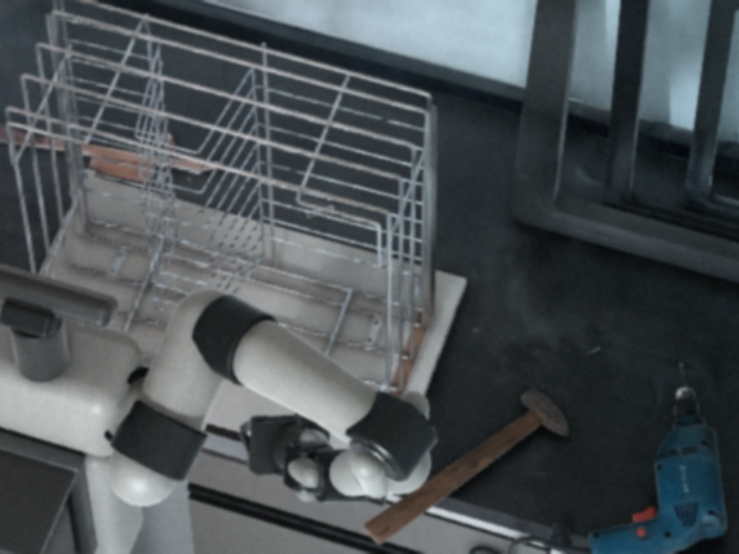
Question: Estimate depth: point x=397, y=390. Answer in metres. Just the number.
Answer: 4.41

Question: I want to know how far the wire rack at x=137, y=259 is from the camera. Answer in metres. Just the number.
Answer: 4.53

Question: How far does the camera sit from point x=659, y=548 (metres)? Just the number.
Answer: 4.28

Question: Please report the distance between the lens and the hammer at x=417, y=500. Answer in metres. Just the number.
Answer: 4.33

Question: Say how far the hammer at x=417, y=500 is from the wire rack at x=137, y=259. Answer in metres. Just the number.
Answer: 0.51

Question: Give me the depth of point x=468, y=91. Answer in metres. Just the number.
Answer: 4.66

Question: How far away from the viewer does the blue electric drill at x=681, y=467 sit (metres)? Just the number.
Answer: 4.31

